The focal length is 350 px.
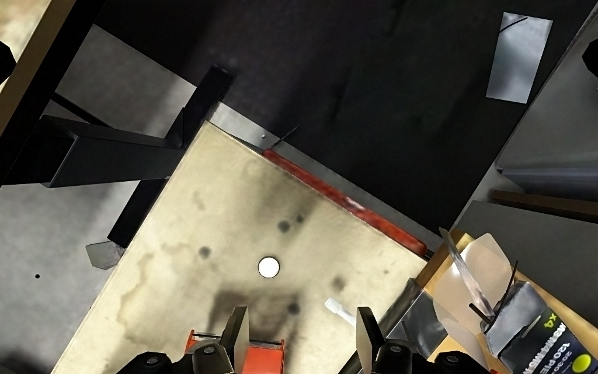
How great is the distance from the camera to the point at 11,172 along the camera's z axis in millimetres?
467

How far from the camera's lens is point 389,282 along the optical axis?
0.802 ft

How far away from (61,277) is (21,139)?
3.057 feet

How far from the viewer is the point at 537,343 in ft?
0.652

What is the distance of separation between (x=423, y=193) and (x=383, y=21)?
589 millimetres

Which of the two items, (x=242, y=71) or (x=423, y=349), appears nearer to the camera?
(x=423, y=349)

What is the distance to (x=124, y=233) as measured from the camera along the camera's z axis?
1.077 metres

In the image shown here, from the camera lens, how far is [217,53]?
1.142 meters

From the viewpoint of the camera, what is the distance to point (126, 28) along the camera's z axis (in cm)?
112.9

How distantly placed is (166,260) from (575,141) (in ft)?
3.155

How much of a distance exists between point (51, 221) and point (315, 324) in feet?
4.086

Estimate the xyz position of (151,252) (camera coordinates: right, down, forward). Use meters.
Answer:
(-0.103, 0.046, 0.243)

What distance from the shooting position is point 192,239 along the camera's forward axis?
24.3 cm

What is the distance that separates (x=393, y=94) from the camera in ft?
3.824

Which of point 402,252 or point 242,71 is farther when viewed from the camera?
point 242,71

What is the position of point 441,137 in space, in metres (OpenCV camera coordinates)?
(0.483, -0.167, 1.179)
